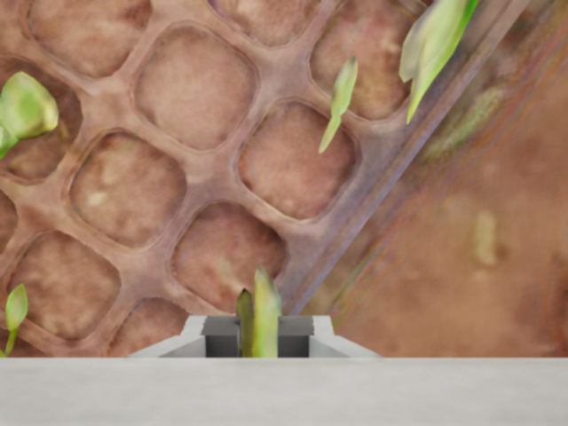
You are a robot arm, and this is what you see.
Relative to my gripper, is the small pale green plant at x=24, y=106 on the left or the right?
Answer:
left
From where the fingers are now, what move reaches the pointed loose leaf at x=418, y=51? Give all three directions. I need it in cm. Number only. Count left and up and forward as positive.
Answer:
-5.1, 8.2, 4.2
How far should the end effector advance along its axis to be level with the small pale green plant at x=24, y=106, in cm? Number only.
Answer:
3.7
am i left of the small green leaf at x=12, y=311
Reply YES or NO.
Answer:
NO.
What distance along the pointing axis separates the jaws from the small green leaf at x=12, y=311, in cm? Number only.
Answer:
3.7
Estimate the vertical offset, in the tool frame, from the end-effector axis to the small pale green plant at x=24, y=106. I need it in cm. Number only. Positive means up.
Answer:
6.4
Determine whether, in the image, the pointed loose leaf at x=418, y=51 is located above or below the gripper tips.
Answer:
Above.
